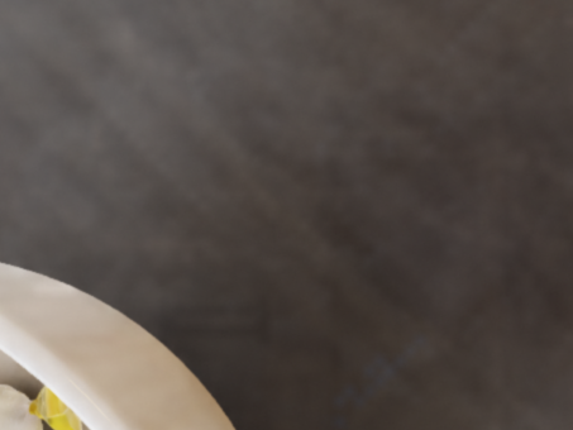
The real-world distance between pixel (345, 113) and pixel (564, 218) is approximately 55 mm.
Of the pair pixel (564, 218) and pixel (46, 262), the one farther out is pixel (46, 262).
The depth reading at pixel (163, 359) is 181 mm.
